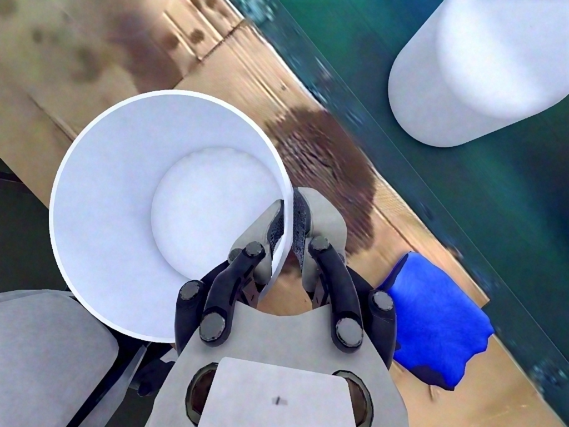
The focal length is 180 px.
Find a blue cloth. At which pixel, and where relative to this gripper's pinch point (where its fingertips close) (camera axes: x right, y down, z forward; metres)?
(448, 314), offset (0.210, 0.141, 0.104)

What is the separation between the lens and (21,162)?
0.836ft

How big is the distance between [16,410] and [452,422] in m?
0.51

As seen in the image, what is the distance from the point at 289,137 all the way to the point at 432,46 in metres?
0.17

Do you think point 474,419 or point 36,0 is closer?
point 36,0

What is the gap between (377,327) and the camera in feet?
0.22

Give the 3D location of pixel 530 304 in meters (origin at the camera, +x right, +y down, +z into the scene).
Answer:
(0.358, 0.132, 0.264)

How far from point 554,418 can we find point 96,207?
63.0 cm

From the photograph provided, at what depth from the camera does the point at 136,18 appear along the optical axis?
230 millimetres

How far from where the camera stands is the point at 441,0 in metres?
0.24

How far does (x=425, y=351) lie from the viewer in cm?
23.6

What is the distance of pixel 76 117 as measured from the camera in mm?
243

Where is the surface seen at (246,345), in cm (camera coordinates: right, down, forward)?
(-1.2, 4.3, 5.9)

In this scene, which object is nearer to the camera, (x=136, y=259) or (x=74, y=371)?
(x=136, y=259)

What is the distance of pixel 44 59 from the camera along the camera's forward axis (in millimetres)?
238

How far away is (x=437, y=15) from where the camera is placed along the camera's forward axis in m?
0.18

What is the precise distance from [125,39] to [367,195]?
0.37 m

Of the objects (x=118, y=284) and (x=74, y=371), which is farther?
(x=74, y=371)
